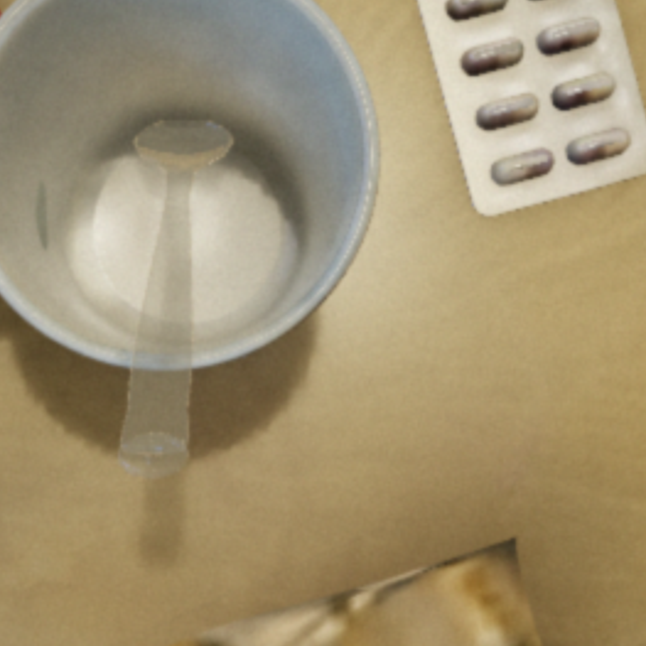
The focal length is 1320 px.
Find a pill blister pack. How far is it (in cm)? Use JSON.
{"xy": [536, 77], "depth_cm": 40.2}
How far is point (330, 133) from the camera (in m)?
0.320
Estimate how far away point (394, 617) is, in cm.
37.4
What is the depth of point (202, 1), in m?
0.299
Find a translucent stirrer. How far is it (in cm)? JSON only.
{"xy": [170, 271], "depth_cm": 30.0}
